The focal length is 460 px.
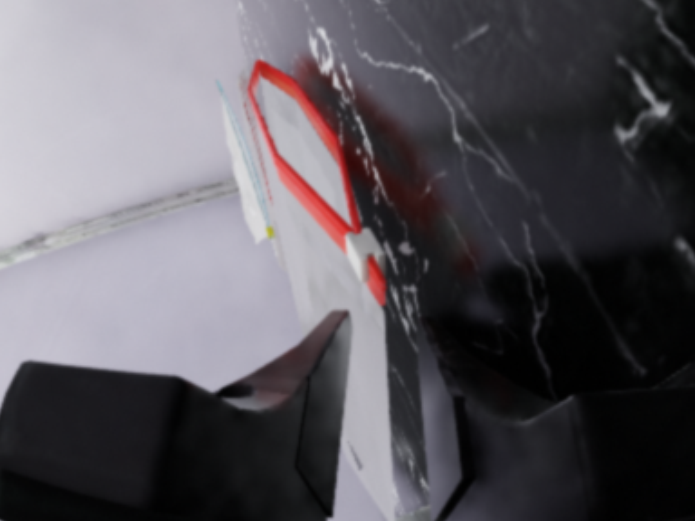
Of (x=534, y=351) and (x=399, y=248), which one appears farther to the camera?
(x=399, y=248)

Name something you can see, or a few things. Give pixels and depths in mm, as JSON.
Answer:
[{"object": "clear zip top bag", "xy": [319, 221], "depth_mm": 174}]

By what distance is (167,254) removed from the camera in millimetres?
857

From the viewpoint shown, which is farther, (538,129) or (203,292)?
(203,292)

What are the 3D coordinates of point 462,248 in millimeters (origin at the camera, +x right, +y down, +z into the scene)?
(28, -3, 110)

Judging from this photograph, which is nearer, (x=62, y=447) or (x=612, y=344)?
(x=62, y=447)

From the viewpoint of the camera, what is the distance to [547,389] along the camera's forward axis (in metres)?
0.085

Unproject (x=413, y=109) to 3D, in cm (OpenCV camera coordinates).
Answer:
(1.7, -3.9, 11.5)

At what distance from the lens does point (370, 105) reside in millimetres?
148

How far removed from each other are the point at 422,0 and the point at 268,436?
0.093 m

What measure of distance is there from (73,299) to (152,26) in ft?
1.729

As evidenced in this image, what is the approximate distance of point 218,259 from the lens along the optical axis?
0.851 metres

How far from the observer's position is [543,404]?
0.071 m

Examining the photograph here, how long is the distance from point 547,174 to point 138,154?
0.880 meters

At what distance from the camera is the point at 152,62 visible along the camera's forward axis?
67.5 centimetres

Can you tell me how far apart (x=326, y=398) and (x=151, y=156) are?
0.844 metres

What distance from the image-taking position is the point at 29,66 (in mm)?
582

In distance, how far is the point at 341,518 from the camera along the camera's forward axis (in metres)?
0.603
